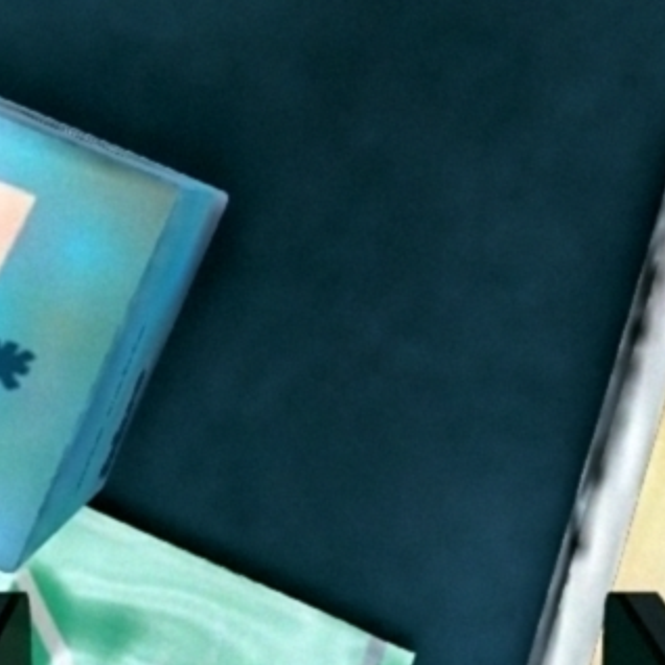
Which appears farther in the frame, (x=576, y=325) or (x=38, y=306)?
(x=576, y=325)

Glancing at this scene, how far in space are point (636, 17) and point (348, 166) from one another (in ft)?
0.24

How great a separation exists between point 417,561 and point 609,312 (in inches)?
2.77

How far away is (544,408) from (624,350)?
0.02 m

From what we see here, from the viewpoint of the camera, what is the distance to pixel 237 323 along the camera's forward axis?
0.867 ft

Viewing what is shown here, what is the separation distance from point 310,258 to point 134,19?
6.6 cm

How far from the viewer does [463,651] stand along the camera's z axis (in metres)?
0.27

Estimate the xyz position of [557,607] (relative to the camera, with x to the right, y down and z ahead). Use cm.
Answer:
(4.8, 5.9, 26.3)

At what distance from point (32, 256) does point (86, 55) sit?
76mm

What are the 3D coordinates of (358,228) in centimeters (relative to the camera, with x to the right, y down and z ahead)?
(0.6, -2.3, 26.5)

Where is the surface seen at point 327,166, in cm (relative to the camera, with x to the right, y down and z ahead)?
(-0.1, -3.7, 26.3)

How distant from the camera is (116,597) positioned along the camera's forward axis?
0.857 ft

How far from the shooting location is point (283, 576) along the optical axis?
10.59 inches

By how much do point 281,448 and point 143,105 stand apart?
8.2 cm

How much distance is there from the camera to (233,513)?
26.7 cm

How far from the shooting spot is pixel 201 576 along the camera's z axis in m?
0.26

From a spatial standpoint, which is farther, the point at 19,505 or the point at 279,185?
the point at 279,185

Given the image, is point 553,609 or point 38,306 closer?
point 38,306

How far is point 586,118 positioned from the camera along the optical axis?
0.872ft

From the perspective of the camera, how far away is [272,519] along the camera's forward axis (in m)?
0.27

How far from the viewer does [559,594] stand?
0.867 ft
